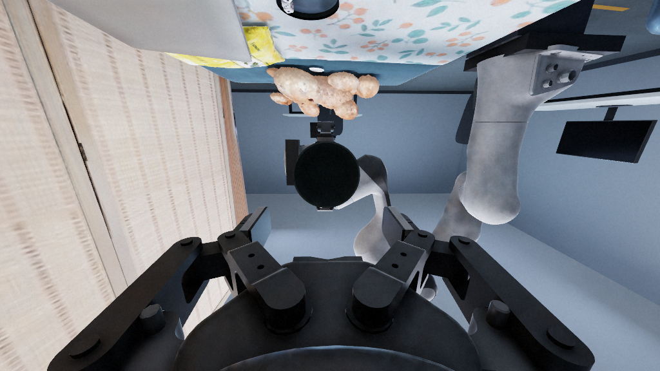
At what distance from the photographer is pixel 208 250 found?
98 millimetres

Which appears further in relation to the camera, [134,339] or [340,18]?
[340,18]

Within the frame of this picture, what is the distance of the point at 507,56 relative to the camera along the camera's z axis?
423 mm

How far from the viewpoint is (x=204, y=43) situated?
317mm

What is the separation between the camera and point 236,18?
0.780 ft

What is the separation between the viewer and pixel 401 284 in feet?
0.204

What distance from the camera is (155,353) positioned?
0.056 m

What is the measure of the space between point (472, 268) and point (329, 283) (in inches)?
2.35

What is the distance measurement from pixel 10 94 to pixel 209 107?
1.545 feet

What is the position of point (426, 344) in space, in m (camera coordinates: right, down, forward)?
(0.026, 0.043, 0.053)

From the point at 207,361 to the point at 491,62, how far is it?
65.2cm

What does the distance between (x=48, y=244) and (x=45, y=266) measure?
0.131 ft

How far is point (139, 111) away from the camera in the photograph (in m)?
0.505

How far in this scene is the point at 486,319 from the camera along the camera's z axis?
0.218 ft

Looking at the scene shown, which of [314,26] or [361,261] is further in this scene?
[314,26]

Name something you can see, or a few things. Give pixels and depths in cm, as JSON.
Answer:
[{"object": "brown teddy bear", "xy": [337, 85], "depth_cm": 67.3}]

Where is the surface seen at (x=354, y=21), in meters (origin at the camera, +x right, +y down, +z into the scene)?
(0.041, -0.280, 0.336)

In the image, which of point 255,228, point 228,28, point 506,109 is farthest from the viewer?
point 506,109
